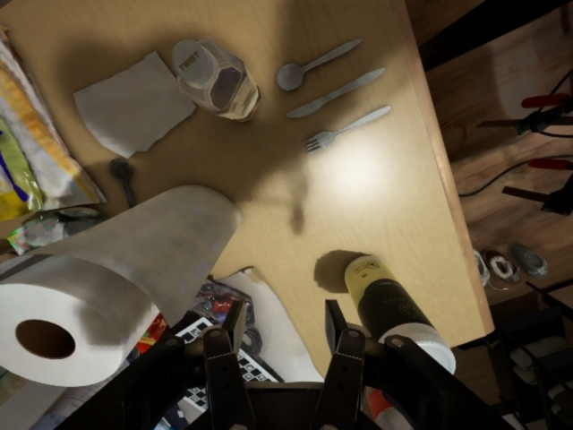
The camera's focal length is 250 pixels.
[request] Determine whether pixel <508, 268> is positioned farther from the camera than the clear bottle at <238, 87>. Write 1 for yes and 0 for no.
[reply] 1
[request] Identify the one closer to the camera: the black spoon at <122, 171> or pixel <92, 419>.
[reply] That would be pixel <92, 419>.
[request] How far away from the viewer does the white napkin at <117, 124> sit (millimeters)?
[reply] Roughly 415 mm from the viewpoint.
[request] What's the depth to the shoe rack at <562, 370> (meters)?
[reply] Approximately 1.064 m.
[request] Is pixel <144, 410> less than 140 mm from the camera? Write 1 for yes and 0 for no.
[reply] 1
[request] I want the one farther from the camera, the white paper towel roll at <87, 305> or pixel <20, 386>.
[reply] That would be pixel <20, 386>.
